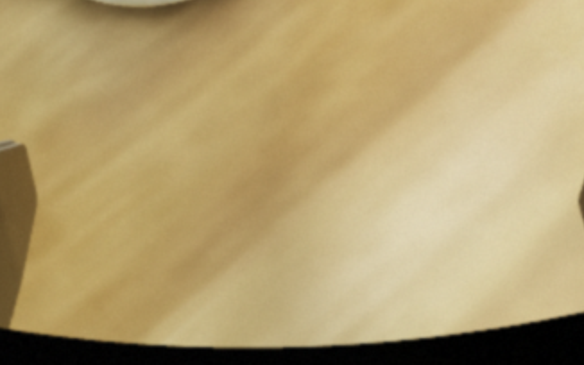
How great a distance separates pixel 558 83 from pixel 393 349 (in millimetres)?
219

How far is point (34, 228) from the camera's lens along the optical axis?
211 mm

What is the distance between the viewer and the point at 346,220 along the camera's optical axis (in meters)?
0.213

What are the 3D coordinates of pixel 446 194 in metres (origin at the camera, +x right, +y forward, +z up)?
(0.034, 0.216, -0.002)

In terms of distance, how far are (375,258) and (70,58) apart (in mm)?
84

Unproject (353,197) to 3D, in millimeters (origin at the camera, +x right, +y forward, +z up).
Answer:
(13, 216, -3)

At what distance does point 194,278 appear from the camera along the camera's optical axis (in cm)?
20.8

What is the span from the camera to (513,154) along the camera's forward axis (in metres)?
0.220

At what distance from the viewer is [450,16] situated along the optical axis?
23.4cm

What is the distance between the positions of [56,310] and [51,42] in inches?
2.56

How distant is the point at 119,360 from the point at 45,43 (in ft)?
0.724

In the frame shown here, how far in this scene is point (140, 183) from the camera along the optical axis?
21.6 cm

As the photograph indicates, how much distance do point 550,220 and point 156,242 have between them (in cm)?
8.5

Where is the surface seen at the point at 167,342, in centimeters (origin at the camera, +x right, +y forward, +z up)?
(-2.5, 20.2, -3.3)

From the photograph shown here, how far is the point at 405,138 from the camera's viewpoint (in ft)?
0.726

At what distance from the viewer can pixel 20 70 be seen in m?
0.226

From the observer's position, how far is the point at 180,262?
0.209 m
